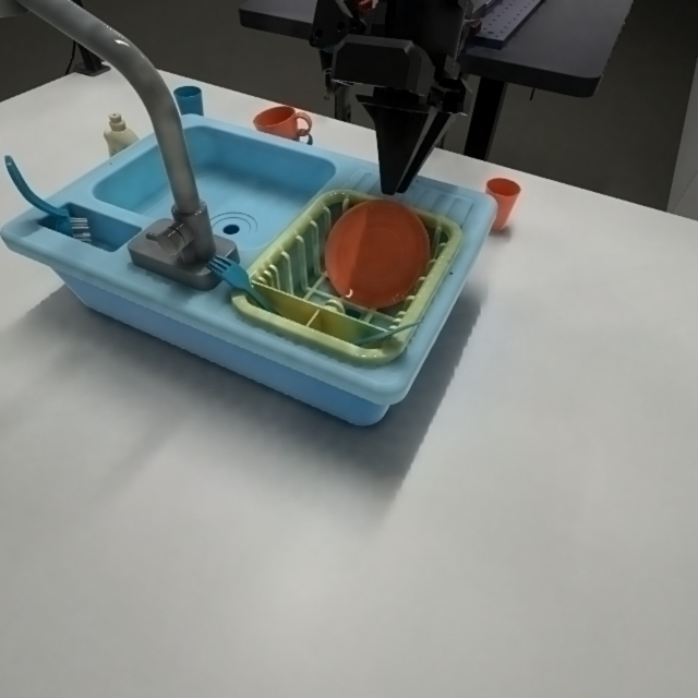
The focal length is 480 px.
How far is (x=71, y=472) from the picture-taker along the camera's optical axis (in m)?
0.379

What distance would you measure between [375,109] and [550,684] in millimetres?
413

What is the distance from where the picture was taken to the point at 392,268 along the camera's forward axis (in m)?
0.440

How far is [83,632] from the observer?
0.309 meters

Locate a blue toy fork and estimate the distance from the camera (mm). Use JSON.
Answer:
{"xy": [231, 273], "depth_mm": 364}

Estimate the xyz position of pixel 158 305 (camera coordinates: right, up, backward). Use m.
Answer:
(-0.148, 0.034, -0.375)

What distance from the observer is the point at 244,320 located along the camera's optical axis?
14.07 inches

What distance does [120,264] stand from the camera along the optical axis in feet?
1.295

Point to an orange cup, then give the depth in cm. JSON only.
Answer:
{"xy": [284, 123], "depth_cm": 62.4}

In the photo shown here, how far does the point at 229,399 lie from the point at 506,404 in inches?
9.80

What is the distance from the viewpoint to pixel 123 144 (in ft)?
1.913

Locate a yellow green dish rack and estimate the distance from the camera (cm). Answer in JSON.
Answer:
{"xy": [323, 329], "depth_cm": 37.4}

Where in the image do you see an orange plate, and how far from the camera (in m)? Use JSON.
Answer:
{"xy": [361, 263], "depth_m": 0.449}

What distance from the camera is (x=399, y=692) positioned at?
0.965 ft

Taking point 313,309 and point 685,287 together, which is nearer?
point 313,309

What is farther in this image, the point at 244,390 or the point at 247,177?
the point at 247,177

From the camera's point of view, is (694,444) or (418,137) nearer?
(418,137)

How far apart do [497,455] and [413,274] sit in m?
0.172

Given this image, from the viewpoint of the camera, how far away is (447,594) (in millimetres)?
330

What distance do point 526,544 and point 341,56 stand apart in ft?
1.191

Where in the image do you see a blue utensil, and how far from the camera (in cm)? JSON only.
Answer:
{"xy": [26, 192], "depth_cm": 41.4}

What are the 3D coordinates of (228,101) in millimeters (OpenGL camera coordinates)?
(-206, 422, -820)
